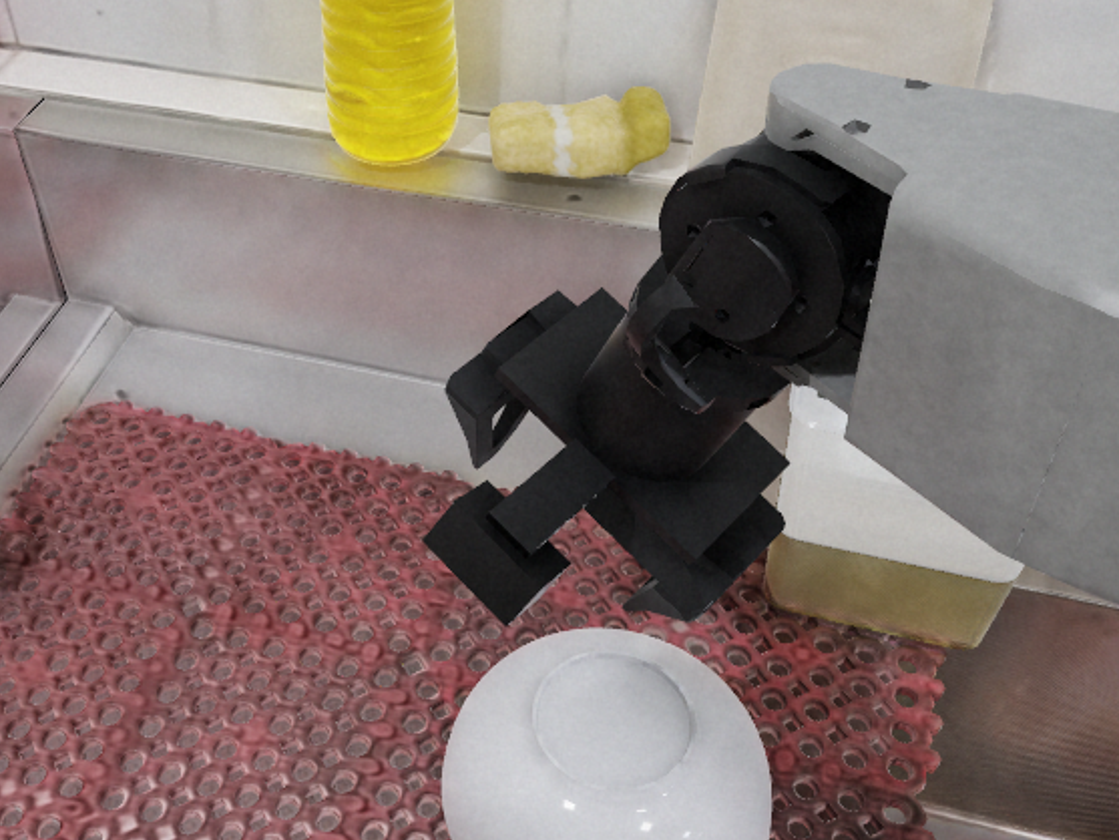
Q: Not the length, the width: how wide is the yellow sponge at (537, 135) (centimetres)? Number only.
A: 5
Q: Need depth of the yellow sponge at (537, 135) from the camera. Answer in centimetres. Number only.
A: 76
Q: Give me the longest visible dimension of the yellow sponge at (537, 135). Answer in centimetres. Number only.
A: 11
